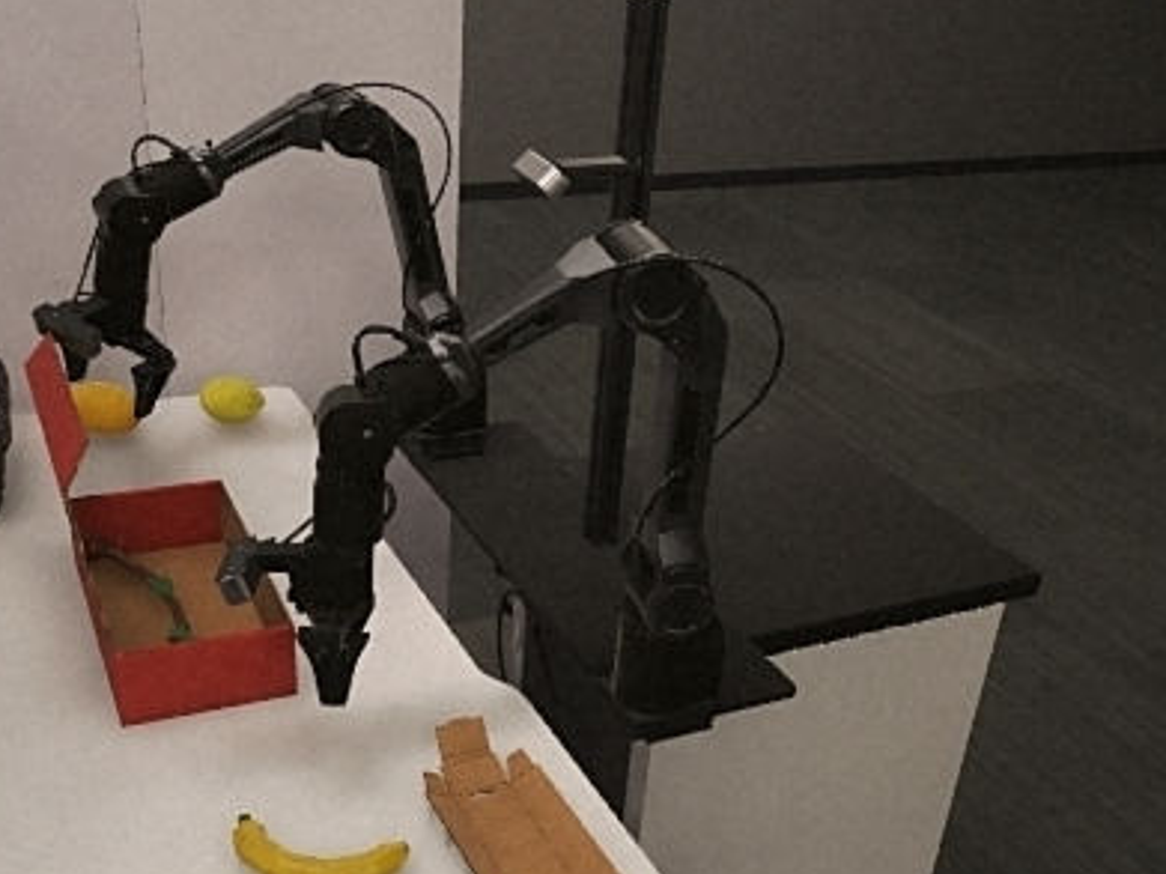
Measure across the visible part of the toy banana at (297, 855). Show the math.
Real span ≈ 13.2 cm
Opposite edges: (233, 845), (397, 873)
Span in the image = sqrt((397 - 233)^2 + (873 - 845)^2) = 166 px
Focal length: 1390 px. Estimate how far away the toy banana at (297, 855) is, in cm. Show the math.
Distance from the camera = focal length * real span / span in the image = 1390 * 13.2 / 166 = 110.5 cm
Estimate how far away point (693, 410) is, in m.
1.12
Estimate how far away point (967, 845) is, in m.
2.33
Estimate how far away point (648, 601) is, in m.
1.18
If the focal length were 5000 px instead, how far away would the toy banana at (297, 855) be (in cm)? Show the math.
Distance from the camera = focal length * real span / span in the image = 5000 * 13.2 / 166 = 397.6 cm
